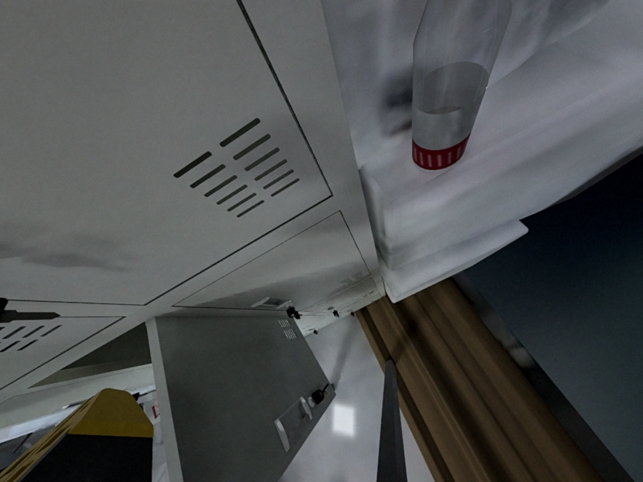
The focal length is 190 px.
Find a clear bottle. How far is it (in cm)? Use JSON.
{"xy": [453, 27], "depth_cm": 13.3}
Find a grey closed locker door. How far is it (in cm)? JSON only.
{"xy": [113, 122], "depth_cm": 9.0}
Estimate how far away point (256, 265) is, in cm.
25.9
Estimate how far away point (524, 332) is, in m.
0.94
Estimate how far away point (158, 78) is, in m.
0.08
